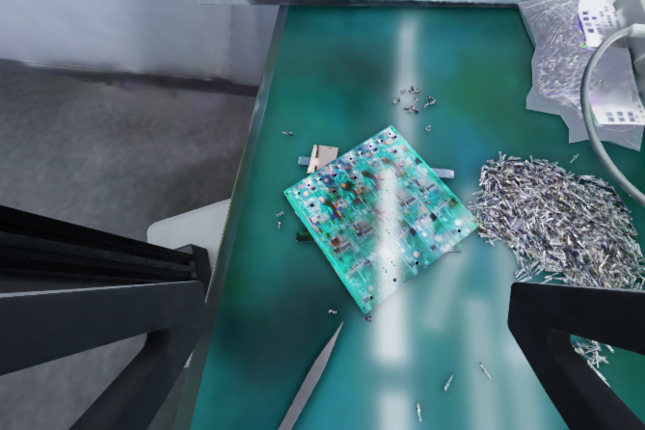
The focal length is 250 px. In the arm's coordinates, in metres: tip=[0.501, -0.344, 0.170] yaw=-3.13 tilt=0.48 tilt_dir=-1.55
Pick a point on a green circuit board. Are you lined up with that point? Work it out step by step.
Green circuit board: pixel (368, 237)
Spot straight below the gripper: (355, 298)
Offset right in the picture ~ 0.014 m
Offset up in the picture ~ 0.057 m
Picture right, in the arm's axes = (cos(yaw), sin(yaw)) = (cos(-3.13), sin(-3.13)) = (-1.000, -0.012)
Picture up, in the arm's axes = (-sin(yaw), cos(yaw)) = (0.012, -1.000)
Move = offset right * picture right + offset up * picture up = 0.014 * (-1.000, -0.012) + 0.057 * (0.012, -1.000) = (-0.013, -0.057) m
Goal = tip + move = (0.501, -0.344) + (-0.013, -0.057) = (0.488, -0.401) m
Length of the move = sqrt((-0.013)**2 + (-0.057)**2) = 0.058 m
Lined up (within 0.02 m)? 0.058 >= 0.02, so no
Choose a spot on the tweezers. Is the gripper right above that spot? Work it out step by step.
Tweezers: pixel (294, 409)
Spot straight below the gripper: (355, 298)
Offset right in the picture ~ -0.051 m
Offset up in the picture ~ -0.087 m
Picture right, in the arm's axes = (cos(yaw), sin(yaw)) = (cos(-3.13), sin(-3.13)) = (-1.000, -0.012)
Picture up, in the arm's axes = (-sin(yaw), cos(yaw)) = (0.012, -1.000)
Move = offset right * picture right + offset up * picture up = -0.051 * (-1.000, -0.012) + (-0.087) * (0.012, -1.000) = (0.050, 0.088) m
Goal = tip + move = (0.501, -0.344) + (0.050, 0.088) = (0.551, -0.256) m
Length of the move = sqrt(0.050**2 + 0.088**2) = 0.101 m
Lined up (within 0.02 m)? 0.101 >= 0.02, so no
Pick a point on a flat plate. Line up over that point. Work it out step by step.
Flat plate: pixel (319, 151)
Spot straight below the gripper: (355, 298)
Offset right in the picture ~ -0.040 m
Offset up in the picture ~ 0.156 m
Picture right, in the arm's axes = (cos(yaw), sin(yaw)) = (cos(-3.13), sin(-3.13)) = (-1.000, -0.012)
Picture up, in the arm's axes = (-sin(yaw), cos(yaw)) = (0.012, -1.000)
Move = offset right * picture right + offset up * picture up = -0.040 * (-1.000, -0.012) + 0.156 * (0.012, -1.000) = (0.042, -0.156) m
Goal = tip + move = (0.501, -0.344) + (0.042, -0.156) = (0.543, -0.500) m
Length of the move = sqrt(0.042**2 + (-0.156)**2) = 0.162 m
Lined up already (within 0.02 m)? 0.162 >= 0.02, so no
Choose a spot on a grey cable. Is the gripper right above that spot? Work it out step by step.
Grey cable: pixel (620, 179)
Spot straight below the gripper: (355, 298)
Offset right in the picture ~ 0.244 m
Offset up in the picture ~ 0.103 m
Picture right, in the arm's axes = (cos(yaw), sin(yaw)) = (cos(-3.13), sin(-3.13)) = (-1.000, -0.012)
Picture up, in the arm's axes = (-sin(yaw), cos(yaw)) = (0.012, -1.000)
Move = offset right * picture right + offset up * picture up = 0.244 * (-1.000, -0.012) + 0.103 * (0.012, -1.000) = (-0.243, -0.106) m
Goal = tip + move = (0.501, -0.344) + (-0.243, -0.106) = (0.258, -0.450) m
Length of the move = sqrt((-0.243)**2 + (-0.106)**2) = 0.265 m
Lined up (within 0.02 m)? 0.265 >= 0.02, so no
